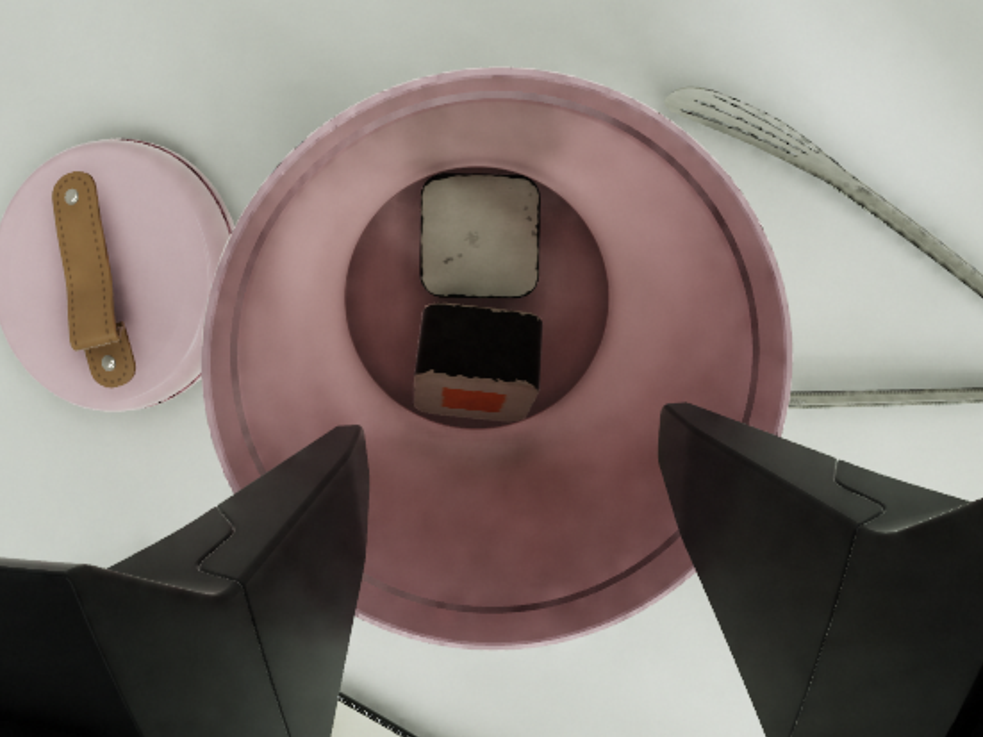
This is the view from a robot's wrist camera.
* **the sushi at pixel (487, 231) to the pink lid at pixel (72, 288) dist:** 0.155 m
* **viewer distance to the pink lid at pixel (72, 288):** 0.239 m
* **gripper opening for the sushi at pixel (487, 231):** 0.040 m
